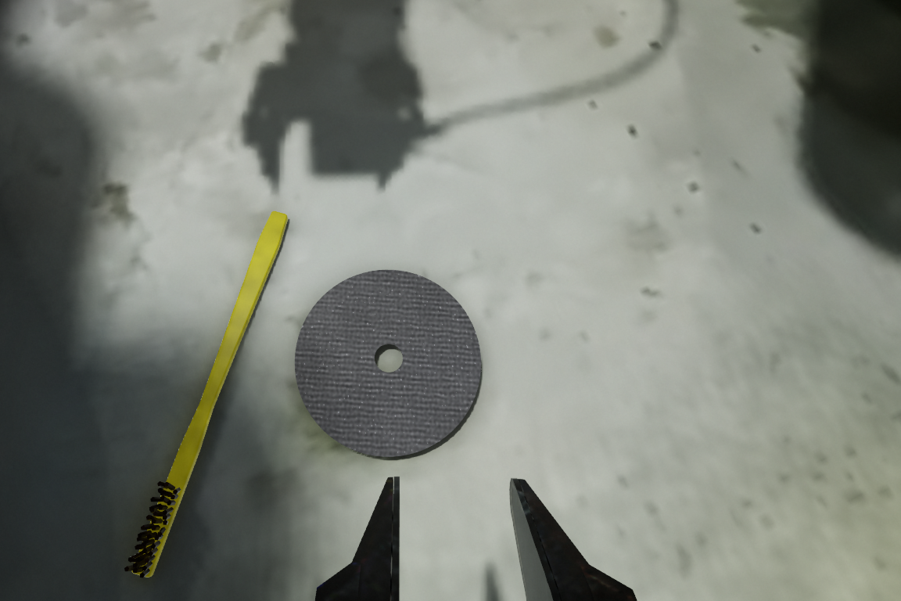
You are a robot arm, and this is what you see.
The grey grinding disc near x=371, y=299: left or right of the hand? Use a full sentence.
In the photo, the grey grinding disc near x=371, y=299 is found to the left of the gripper.
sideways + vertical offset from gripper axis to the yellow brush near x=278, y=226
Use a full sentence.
The alignment correction needed for the yellow brush near x=278, y=226 in the gripper's frame is 86 millimeters left and 27 millimeters down.
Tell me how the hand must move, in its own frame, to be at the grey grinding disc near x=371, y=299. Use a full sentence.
The hand-frame displacement from the fingertips to the grey grinding disc near x=371, y=299 is 28 millimeters left, 62 millimeters down and 228 millimeters forward.
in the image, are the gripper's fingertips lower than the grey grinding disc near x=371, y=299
Yes.
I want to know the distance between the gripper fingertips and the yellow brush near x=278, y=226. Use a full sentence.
The gap from the gripper tips to the yellow brush near x=278, y=226 is around 273 millimeters.
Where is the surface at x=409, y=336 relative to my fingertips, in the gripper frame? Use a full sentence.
In the end effector's own frame, reaching the surface at x=409, y=336 takes a move of 6 millimeters left, 79 millimeters down and 215 millimeters forward.
